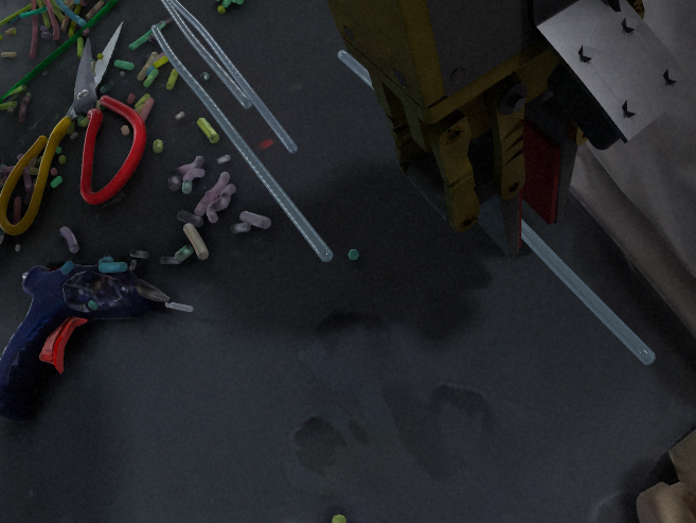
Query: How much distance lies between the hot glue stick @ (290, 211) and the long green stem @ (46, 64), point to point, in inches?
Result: roughly 14.7 in
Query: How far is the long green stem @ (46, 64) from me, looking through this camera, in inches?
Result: roughly 19.3 in
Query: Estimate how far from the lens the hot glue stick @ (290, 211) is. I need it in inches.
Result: roughly 12.3 in
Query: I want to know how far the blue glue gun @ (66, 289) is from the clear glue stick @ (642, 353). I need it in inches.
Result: roughly 12.4 in
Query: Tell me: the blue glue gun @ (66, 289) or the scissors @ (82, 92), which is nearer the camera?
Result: the blue glue gun
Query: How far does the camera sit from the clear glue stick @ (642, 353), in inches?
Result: roughly 8.9 in
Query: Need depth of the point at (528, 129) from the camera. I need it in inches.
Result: roughly 7.8 in
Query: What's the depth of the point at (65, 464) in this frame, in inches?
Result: roughly 11.2 in
